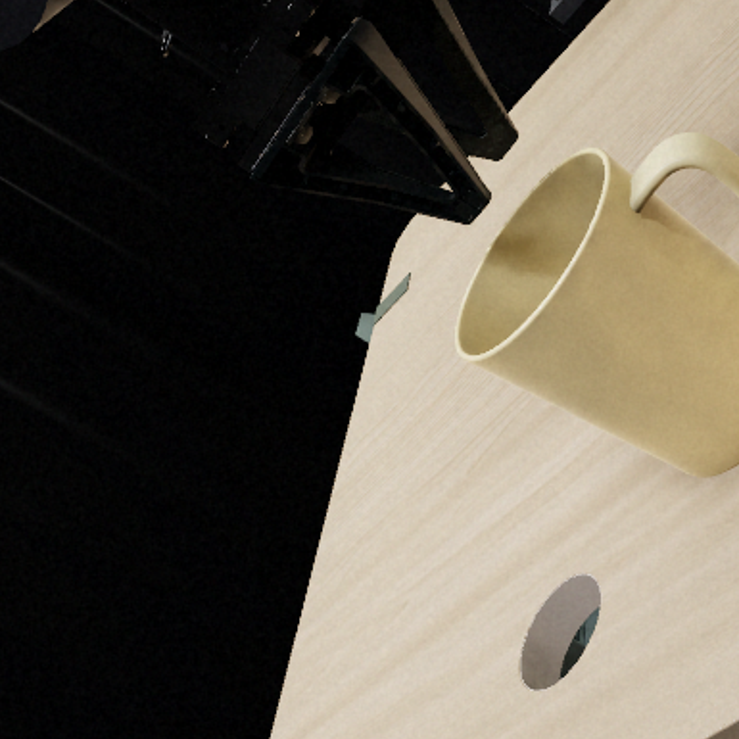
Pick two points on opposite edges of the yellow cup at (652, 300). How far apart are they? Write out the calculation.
Actual span ≈ 10.5 cm
Edges: (590, 423), (730, 149)
Span in the image = sqrt((730 - 590)^2 + (423 - 149)^2) = 308 px
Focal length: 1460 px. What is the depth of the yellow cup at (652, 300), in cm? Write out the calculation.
Distance from the camera = focal length * actual span / span in the image = 1460 * 10.5 / 308 = 49.8 cm
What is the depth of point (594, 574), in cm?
56.7
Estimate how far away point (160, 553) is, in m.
2.054
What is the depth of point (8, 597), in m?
1.865
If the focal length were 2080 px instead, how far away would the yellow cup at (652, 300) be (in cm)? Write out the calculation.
Distance from the camera = focal length * actual span / span in the image = 2080 * 10.5 / 308 = 70.9 cm
